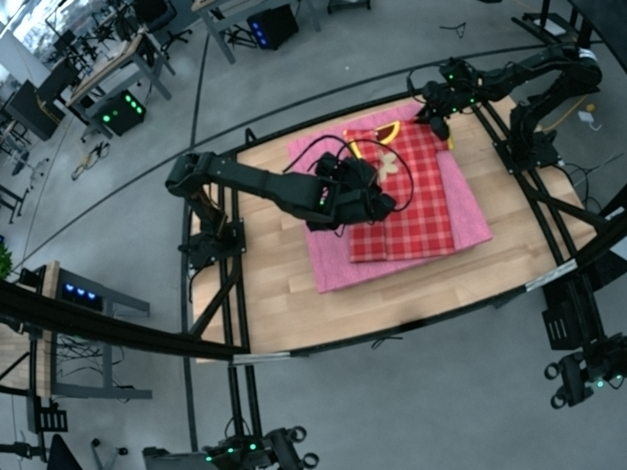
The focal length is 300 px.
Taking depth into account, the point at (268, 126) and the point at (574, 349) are 246.4 centimeters apart.
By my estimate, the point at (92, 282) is 154.7 centimeters from the camera.
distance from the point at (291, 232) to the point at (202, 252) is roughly 29.6 centimeters
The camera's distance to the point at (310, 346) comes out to 72.5 centimeters.
